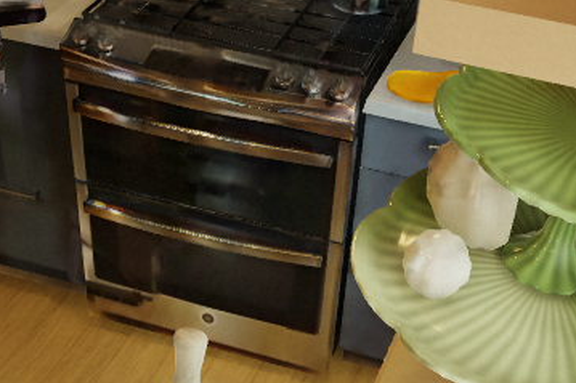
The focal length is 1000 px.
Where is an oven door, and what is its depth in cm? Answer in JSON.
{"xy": [182, 255], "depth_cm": 272.6}
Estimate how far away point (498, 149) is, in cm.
66.0
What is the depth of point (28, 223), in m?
2.912
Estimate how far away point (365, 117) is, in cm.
243.0
